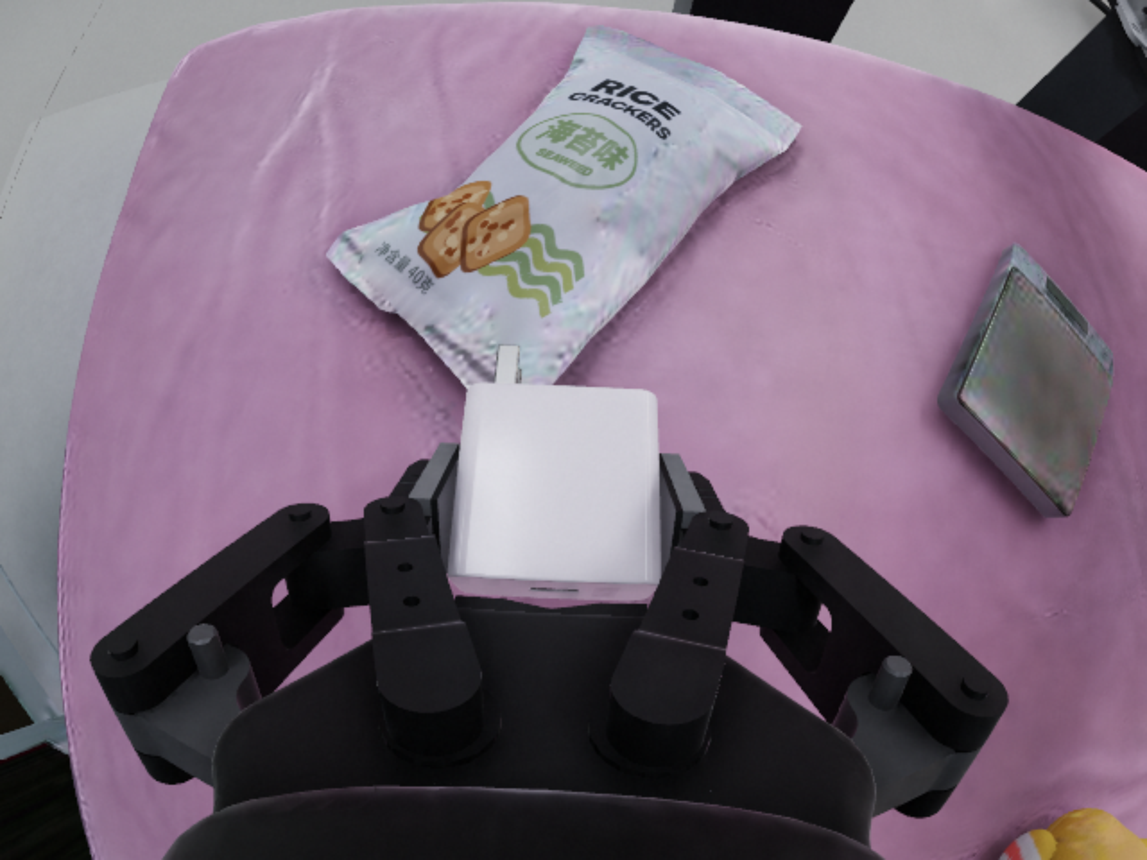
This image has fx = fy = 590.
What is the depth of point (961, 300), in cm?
25.9
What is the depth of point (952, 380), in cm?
24.1
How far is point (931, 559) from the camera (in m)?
0.24
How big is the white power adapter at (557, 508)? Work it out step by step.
Actual size ~ 5.4 cm
Edge pixels: (553, 598), (564, 385)
Size in pixels = sqrt((564 - 553)**2 + (598 - 385)**2) = 213 px
